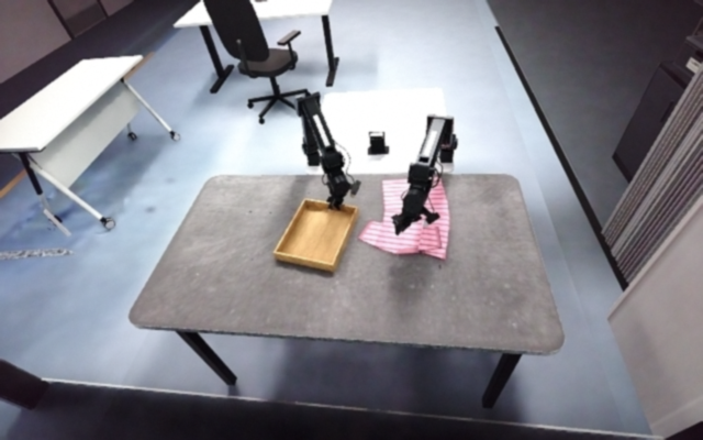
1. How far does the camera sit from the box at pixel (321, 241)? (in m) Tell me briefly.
1.36 meters from the camera.
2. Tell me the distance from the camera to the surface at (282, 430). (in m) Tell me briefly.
Looks like 1.62 meters.
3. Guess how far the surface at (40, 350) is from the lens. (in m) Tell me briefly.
That's 2.03 meters.
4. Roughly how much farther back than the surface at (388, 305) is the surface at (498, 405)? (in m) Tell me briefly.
By about 0.45 meters.
